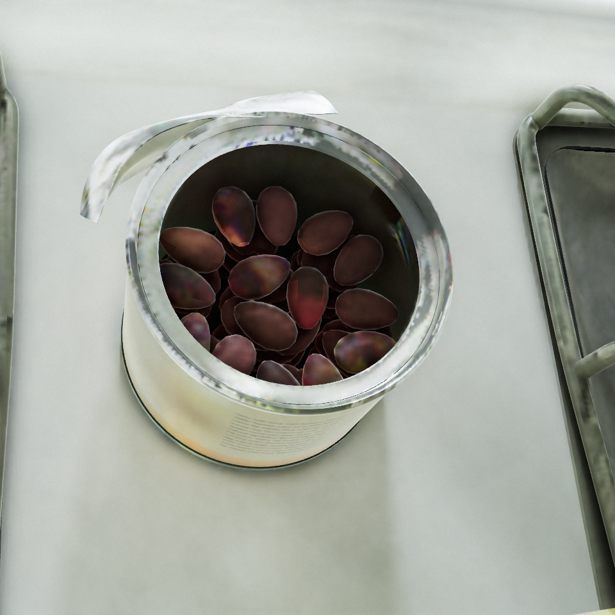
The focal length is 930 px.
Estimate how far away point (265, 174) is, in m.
0.28
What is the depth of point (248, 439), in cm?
24.8
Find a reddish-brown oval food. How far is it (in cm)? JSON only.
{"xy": [277, 336], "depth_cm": 25.6}
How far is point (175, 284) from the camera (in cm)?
25.3
